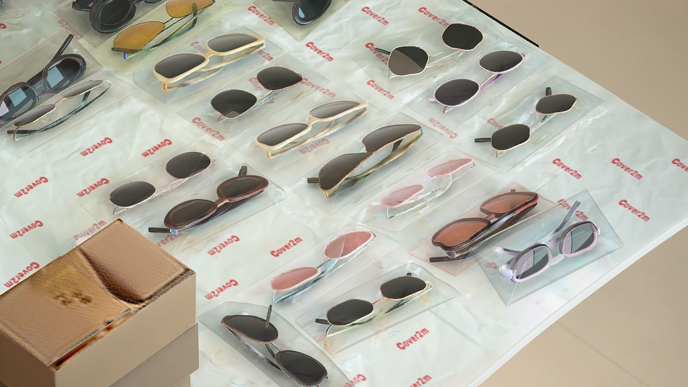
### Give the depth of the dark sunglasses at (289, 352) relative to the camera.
The dark sunglasses at (289, 352) appear at a camera distance of 2.75 m.

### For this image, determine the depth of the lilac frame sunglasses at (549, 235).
In this image, the depth of the lilac frame sunglasses at (549, 235) is roughly 2.86 m.

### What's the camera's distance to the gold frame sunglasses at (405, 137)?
Along the camera's viewing axis, the gold frame sunglasses at (405, 137) are 2.99 m out.

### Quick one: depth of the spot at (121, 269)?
Along the camera's viewing axis, the spot at (121, 269) is 2.59 m out.

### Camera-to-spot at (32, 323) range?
The distance from the camera to the spot at (32, 323) is 2.53 m.

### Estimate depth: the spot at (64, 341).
Along the camera's viewing axis, the spot at (64, 341) is 2.51 m out.

